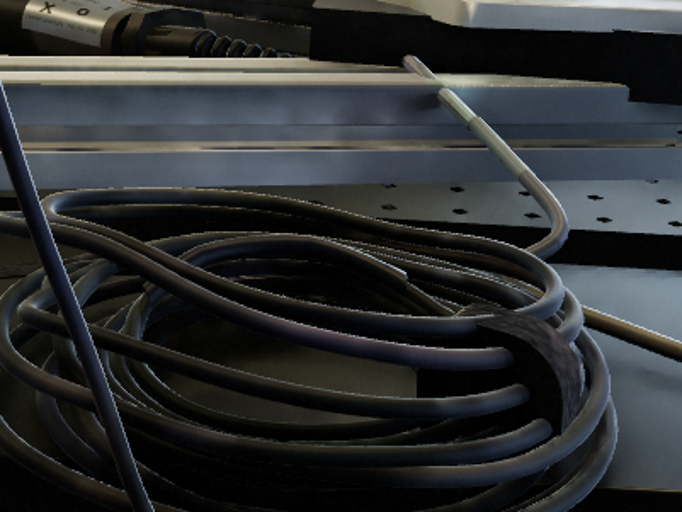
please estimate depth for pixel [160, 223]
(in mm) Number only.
513

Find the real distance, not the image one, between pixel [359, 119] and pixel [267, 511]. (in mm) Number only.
226

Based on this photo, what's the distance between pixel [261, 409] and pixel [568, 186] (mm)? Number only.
200

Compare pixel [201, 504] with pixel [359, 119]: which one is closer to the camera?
pixel [201, 504]

